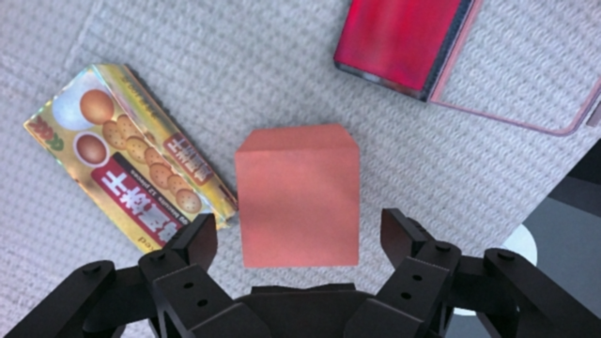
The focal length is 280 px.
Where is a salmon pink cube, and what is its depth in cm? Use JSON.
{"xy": [296, 196], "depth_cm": 16.4}
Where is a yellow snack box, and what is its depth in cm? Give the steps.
Location: (140, 188)
Opposite edges: (96, 203), (178, 129)
Size in the image = √((178 - 96)² + (203 - 129)²) = 110 px
Actual size ≈ 8.3 cm
Distance from the camera = focal length × actual size / size in the image = 280 × 8.3 / 110 = 21.1 cm
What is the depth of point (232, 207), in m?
0.230
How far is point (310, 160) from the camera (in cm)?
15.9
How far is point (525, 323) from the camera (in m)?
0.076
